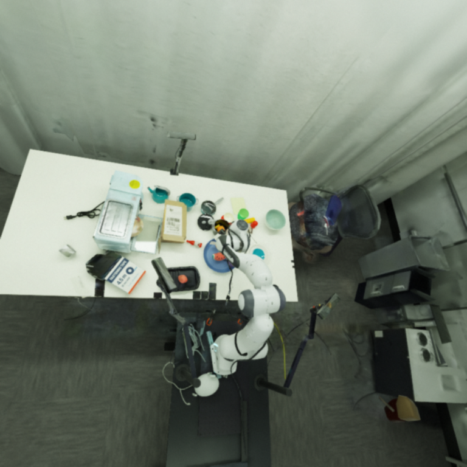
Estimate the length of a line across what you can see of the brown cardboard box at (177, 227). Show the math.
True size ~ 15.4 cm
Opposite edges: (161, 226), (186, 228)
Apparent size = sqrt((186 - 161)**2 + (228 - 226)**2) = 25 px
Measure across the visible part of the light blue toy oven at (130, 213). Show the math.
True size ~ 47.1 cm
Opposite edges: (122, 252), (138, 176)
Apparent size = sqrt((138 - 122)**2 + (252 - 176)**2) = 78 px
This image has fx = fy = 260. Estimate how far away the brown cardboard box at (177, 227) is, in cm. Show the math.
Depth = focal length * true size / apparent size = 260 * 15.4 / 25 = 160.2 cm
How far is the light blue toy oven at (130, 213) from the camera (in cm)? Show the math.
Depth = focal length * true size / apparent size = 260 * 47.1 / 78 = 157.0 cm
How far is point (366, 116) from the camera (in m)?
1.831
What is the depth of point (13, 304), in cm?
200.0
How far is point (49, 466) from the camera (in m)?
1.750
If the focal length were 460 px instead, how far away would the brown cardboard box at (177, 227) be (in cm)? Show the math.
Depth = focal length * true size / apparent size = 460 * 15.4 / 25 = 283.4 cm
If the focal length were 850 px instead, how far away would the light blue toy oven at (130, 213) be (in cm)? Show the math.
Depth = focal length * true size / apparent size = 850 * 47.1 / 78 = 513.3 cm
